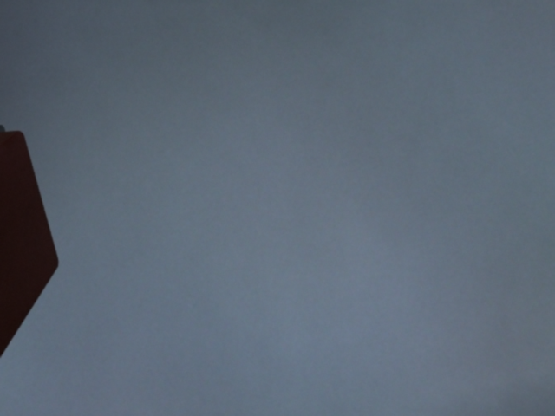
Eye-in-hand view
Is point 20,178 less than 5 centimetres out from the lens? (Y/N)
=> N
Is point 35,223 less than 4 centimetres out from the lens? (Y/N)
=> N
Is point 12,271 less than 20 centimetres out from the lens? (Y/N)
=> Y
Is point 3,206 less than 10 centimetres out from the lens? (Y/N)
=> Y
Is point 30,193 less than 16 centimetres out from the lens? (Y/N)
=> Y
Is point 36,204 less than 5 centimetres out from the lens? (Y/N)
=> N
